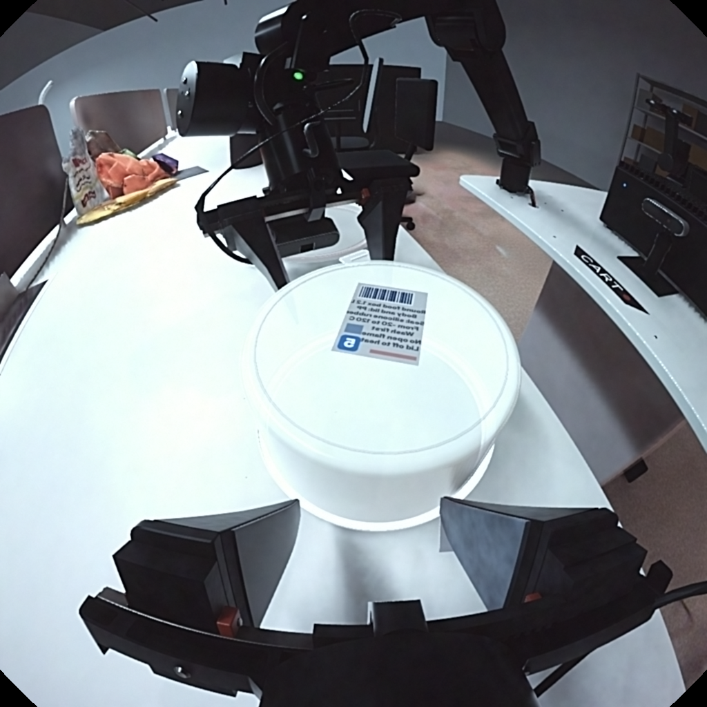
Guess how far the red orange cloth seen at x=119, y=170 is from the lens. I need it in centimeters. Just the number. 56.8
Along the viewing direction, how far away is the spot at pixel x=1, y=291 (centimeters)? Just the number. 31.7
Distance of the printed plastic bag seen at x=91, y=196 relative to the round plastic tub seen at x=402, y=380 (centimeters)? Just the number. 91.6
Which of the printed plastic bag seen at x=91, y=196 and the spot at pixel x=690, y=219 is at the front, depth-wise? spot at pixel x=690, y=219
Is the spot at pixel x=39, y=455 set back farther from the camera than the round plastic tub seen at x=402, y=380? Yep
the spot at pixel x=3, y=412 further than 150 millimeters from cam Yep
